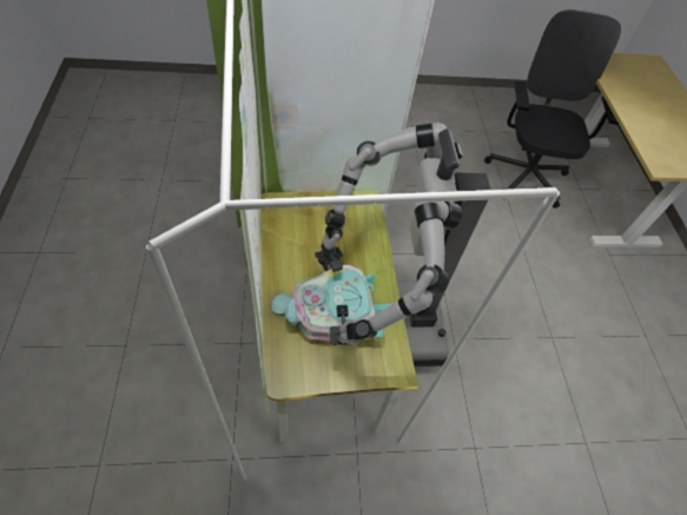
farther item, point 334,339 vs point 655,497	Point 655,497.
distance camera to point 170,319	277 cm.
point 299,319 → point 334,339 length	20 cm.
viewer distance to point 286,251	219 cm.
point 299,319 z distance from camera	193 cm.
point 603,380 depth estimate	276 cm.
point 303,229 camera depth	227 cm.
